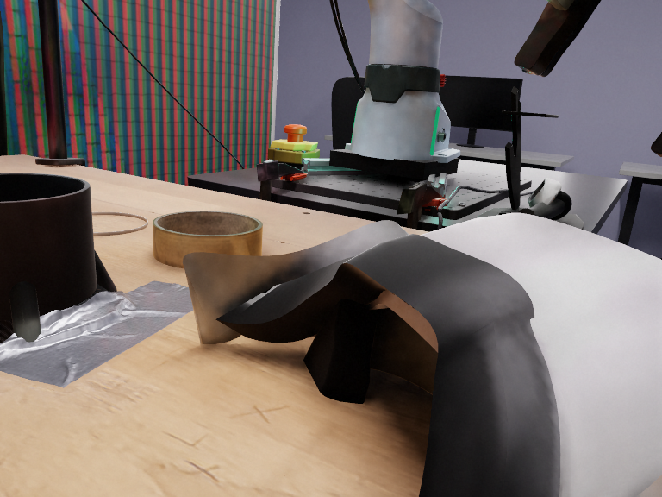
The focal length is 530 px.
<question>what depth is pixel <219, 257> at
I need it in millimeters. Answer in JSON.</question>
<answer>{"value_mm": 250}</answer>
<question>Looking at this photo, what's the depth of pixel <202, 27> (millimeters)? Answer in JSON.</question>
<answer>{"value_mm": 1471}</answer>
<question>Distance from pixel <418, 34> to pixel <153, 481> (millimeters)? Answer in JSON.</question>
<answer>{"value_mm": 748}</answer>
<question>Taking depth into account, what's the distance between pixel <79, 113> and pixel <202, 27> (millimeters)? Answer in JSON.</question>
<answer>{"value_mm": 463}</answer>
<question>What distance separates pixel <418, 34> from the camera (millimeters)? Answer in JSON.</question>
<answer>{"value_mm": 779}</answer>
